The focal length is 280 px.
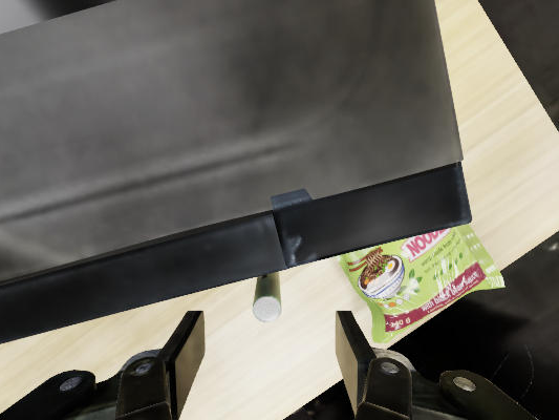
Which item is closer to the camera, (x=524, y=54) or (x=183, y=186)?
(x=183, y=186)

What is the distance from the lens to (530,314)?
109.8 centimetres

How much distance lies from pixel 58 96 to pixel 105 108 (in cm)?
1.9

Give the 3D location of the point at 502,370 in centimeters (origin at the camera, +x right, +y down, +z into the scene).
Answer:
(88.7, 63.4, 111.8)

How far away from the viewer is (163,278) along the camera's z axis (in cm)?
11.9

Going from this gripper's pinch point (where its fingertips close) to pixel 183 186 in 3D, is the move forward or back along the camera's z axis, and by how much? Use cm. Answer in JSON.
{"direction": "back", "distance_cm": 2.1}

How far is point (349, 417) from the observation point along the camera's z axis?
90.6 cm

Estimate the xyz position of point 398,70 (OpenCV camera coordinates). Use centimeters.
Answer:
(4.7, -5.6, 11.2)

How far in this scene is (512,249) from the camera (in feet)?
1.274

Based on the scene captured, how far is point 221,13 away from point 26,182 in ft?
0.342

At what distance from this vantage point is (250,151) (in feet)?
0.372

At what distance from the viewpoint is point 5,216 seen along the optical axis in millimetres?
114

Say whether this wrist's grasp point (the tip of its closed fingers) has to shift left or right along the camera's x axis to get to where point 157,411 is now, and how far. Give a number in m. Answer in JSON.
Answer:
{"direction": "left", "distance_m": 0.023}

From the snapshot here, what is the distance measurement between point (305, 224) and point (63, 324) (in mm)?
115

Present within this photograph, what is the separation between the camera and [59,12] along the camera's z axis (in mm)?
107

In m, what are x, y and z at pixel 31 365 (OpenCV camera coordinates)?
(-0.353, 0.222, 0.391)

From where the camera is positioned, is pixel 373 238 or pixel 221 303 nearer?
pixel 373 238

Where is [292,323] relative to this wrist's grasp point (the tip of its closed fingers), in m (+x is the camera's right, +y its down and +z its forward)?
(0.023, 0.104, 0.258)

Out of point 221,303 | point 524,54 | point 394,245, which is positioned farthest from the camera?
point 524,54

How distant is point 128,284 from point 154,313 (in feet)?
1.019

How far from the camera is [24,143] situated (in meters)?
0.111

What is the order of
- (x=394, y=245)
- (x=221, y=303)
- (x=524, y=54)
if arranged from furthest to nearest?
1. (x=524, y=54)
2. (x=221, y=303)
3. (x=394, y=245)

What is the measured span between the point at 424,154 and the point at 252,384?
408 millimetres

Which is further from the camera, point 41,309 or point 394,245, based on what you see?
point 394,245

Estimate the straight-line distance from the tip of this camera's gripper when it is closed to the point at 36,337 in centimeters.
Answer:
44.0

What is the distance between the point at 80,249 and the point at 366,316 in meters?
0.371

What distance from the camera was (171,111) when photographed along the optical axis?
4.37 inches
